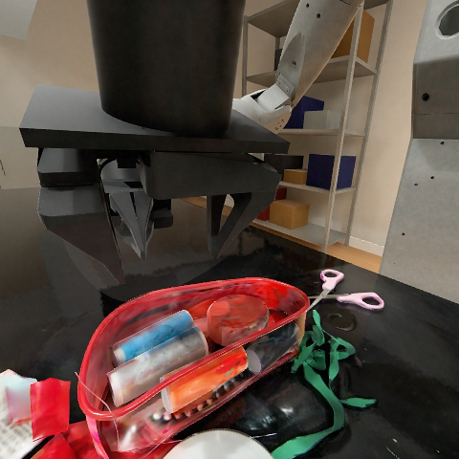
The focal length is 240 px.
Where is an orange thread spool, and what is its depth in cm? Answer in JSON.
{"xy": [204, 382], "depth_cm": 13.8}
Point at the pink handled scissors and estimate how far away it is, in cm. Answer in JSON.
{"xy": [328, 283], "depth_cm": 28.7}
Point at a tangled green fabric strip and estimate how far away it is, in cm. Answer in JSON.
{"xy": [309, 358], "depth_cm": 18.6}
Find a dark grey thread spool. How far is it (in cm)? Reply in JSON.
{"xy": [262, 353], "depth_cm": 16.2}
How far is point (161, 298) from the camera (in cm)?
20.2
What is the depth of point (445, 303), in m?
0.273
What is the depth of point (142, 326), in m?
0.195
